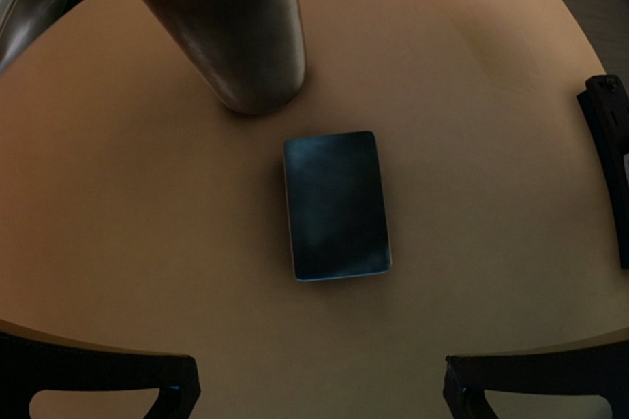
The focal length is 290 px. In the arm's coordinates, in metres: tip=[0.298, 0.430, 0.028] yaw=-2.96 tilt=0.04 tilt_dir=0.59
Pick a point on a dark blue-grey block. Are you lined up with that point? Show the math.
Dark blue-grey block: pixel (343, 233)
Where the gripper would land: (328, 302)
Error right in the picture ≈ 0.008 m
Error up in the picture ≈ 0.045 m
Picture right, in the arm's axes = (cos(yaw), sin(yaw)) = (cos(-2.96), sin(-2.96)) = (-0.984, -0.181)
Picture up, in the arm's axes = (-sin(yaw), cos(yaw)) = (0.181, -0.984)
Move = error right · picture right + error up · picture up = 0.008 · (-0.984, -0.181) + 0.045 · (0.181, -0.984) = (0.000, -0.046) m
New position = tip + move = (0.298, 0.430) + (0.000, -0.046) = (0.298, 0.384) m
Length of the move = √(0.000² + (-0.046)²) = 0.046 m
Lined up (within 0.02 m)? 0.046 ≥ 0.02, so no
